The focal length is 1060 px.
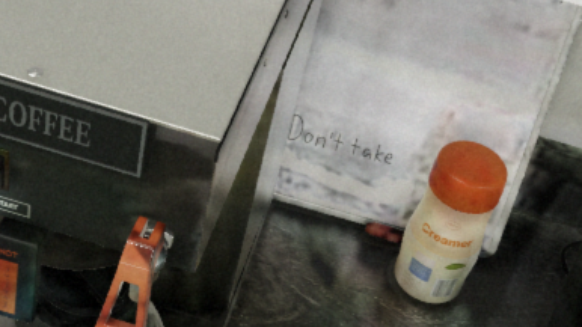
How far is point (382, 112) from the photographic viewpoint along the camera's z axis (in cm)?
113.4

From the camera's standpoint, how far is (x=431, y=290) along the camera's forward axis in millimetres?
1098

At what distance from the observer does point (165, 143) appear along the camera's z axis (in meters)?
0.58

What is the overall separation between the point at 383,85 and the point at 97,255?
488mm

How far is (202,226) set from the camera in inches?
24.14

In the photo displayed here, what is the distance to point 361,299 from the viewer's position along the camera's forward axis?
3.623 ft

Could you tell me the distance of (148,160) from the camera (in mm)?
590

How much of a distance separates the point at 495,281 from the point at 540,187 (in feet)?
0.45

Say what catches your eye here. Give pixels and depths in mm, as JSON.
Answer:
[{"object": "bottle", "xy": [445, 214], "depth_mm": 1036}]

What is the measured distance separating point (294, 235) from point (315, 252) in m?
0.03

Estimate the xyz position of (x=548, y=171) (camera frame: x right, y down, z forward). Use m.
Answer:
(0.297, 0.009, 1.209)

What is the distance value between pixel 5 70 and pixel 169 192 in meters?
0.11

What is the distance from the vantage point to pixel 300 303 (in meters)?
1.08

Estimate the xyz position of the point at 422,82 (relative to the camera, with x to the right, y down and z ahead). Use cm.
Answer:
(14.0, -8.6, 111.5)

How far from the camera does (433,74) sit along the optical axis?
111.1 cm
